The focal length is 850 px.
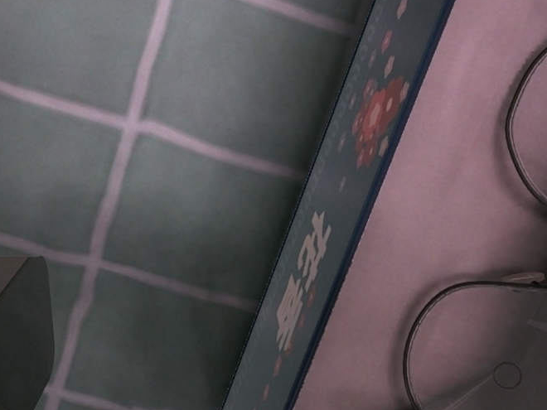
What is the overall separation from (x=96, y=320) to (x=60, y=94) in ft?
0.203

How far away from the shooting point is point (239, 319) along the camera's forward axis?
23.3 cm

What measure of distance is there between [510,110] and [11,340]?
136 mm

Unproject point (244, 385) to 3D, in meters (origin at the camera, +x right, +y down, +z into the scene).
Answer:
(-0.007, 0.045, 0.215)

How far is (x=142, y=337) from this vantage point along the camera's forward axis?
0.766 ft

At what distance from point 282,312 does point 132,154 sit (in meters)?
0.056

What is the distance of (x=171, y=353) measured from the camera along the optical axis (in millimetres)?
236

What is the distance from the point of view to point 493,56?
0.684 feet

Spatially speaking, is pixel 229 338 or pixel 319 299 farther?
pixel 229 338

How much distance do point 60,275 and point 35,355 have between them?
9.2cm

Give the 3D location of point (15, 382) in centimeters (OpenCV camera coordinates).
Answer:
(-3.8, 2.6, 12.7)

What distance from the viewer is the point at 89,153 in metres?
0.216

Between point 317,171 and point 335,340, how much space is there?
0.051 metres

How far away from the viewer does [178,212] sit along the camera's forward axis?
0.223 metres

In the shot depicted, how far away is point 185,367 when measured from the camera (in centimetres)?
23.7

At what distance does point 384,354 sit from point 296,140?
0.064 meters

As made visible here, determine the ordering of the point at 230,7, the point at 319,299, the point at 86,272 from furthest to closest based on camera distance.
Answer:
the point at 86,272, the point at 230,7, the point at 319,299

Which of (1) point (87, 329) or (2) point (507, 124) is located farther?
(1) point (87, 329)

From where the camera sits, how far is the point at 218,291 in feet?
0.755

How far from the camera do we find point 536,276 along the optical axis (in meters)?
0.216

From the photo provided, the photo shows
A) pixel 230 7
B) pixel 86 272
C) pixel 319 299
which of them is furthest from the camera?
pixel 86 272

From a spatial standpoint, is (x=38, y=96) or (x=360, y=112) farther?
(x=38, y=96)

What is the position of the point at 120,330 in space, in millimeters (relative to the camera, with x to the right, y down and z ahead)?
(-41, 34, 232)
